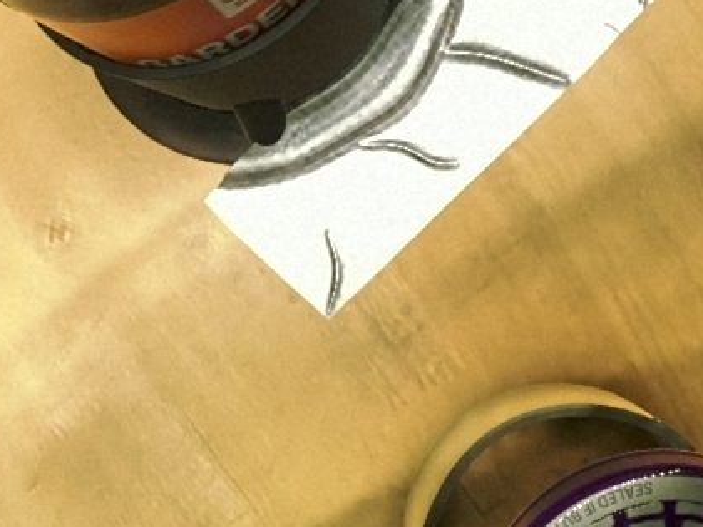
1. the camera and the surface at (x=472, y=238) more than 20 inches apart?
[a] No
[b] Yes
a
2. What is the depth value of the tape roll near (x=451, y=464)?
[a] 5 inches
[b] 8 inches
b
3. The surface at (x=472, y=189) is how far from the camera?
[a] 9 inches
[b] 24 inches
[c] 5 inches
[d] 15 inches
a
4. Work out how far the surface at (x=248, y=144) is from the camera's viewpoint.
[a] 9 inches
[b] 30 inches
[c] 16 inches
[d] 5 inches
a
